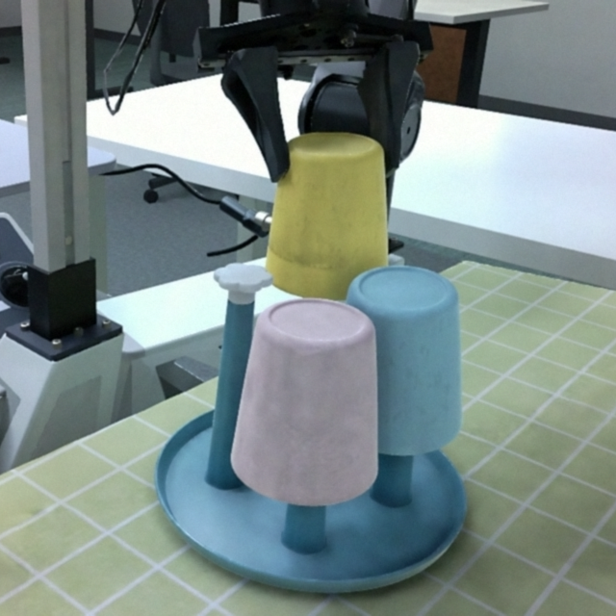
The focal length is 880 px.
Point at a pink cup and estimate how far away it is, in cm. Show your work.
Location: (312, 434)
Endpoints: (304, 298), (304, 505)
Apparent span = 505 − 298 = 207 px
True span ≈ 10.2 cm
Depth = focal length × true span / apparent span = 880 × 10.2 / 207 = 43.4 cm
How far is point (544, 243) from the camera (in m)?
0.941
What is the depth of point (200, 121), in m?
1.413
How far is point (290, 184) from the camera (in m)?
0.501
